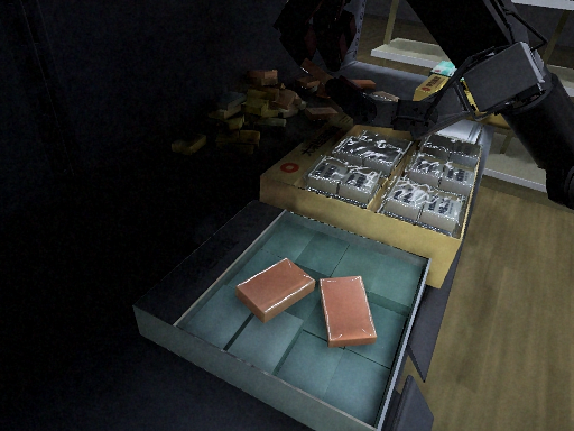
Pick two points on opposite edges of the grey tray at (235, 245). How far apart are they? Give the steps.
Real span ≈ 15.0 cm
Edge pixels: (168, 275), (403, 354)
Span in pixels = √((403 - 168)² + (354 - 275)²) = 248 px
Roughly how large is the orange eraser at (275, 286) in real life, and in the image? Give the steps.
Real span ≈ 4.3 cm
Edge pixels: (246, 306), (302, 269)
Span in pixels = √((302 - 246)² + (306 - 269)²) = 67 px
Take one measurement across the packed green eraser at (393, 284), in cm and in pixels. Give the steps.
Real span ≈ 2.7 cm
Edge pixels: (375, 278), (415, 292)
Span in pixels = √((415 - 375)² + (292 - 278)²) = 42 px
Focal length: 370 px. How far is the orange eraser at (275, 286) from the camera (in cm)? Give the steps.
Depth = focal length × real span / span in pixels = 370 × 4.3 / 67 = 23.7 cm
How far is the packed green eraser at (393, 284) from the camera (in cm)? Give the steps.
Depth = focal length × real span / span in pixels = 370 × 2.7 / 42 = 23.8 cm
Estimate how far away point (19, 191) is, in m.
0.290
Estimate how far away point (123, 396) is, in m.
0.191
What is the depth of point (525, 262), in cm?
174.8
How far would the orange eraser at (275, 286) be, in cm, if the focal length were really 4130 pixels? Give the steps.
Depth = focal length × real span / span in pixels = 4130 × 4.3 / 67 = 265.1 cm
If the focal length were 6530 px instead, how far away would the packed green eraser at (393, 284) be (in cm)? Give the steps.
Depth = focal length × real span / span in pixels = 6530 × 2.7 / 42 = 419.8 cm
